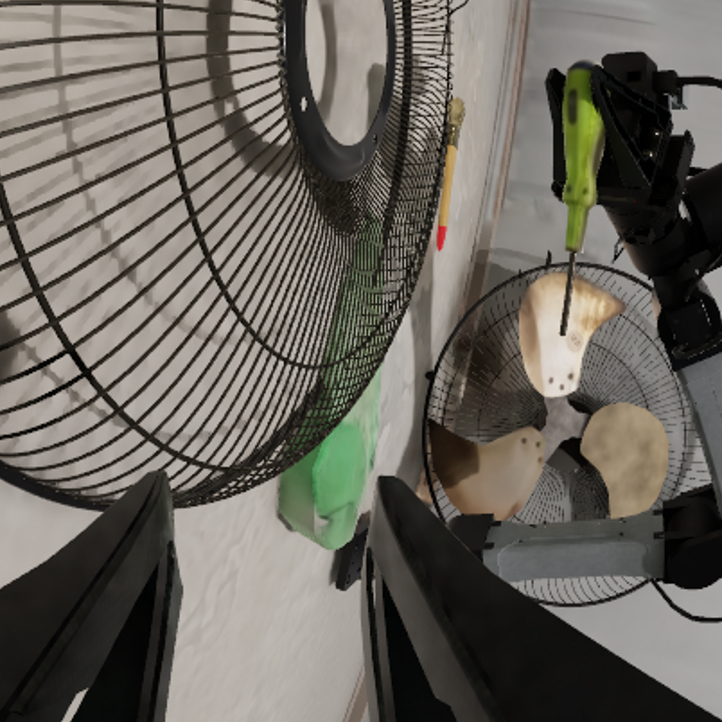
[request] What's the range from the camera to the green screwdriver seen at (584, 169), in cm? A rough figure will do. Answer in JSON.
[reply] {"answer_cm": 34}
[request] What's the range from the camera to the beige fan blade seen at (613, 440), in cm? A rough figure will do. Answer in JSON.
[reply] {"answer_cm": 91}
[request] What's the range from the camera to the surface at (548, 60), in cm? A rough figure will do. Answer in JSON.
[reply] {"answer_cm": 115}
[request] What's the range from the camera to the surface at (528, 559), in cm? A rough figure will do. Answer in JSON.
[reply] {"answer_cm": 60}
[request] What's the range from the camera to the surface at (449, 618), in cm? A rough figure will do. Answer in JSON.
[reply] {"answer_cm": 6}
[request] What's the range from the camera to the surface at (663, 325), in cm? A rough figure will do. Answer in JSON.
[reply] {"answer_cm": 45}
